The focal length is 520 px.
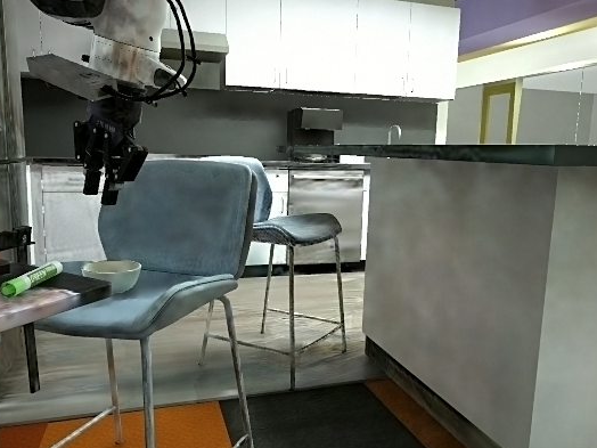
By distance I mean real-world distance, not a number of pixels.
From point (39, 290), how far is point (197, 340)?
199.9 centimetres

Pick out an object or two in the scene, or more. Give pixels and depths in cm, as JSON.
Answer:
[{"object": "stool", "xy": [279, 229], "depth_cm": 198.7}, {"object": "blue grey chair", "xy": [193, 226], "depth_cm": 142.7}]

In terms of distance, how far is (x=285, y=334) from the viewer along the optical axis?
104.83 inches

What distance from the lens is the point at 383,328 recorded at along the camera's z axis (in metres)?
2.199

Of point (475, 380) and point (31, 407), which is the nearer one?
point (475, 380)

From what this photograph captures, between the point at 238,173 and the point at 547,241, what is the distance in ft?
2.695

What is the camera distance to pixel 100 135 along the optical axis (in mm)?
750

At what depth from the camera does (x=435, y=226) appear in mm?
1794

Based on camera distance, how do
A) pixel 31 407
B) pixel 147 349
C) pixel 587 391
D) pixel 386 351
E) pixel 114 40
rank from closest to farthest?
1. pixel 114 40
2. pixel 147 349
3. pixel 587 391
4. pixel 31 407
5. pixel 386 351

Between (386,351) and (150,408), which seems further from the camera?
(386,351)

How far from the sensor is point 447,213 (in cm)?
172.6

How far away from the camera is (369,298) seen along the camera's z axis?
233.4 cm

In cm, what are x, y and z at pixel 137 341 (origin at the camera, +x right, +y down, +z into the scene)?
(-78.9, 57.6, 253.5)

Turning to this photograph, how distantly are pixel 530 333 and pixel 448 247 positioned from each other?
17.29 inches

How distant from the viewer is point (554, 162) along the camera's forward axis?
818 millimetres

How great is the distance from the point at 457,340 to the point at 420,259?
13.44 inches

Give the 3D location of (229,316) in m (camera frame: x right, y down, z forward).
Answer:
(-0.181, 0.243, 1.355)

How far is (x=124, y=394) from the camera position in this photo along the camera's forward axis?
1.982 meters
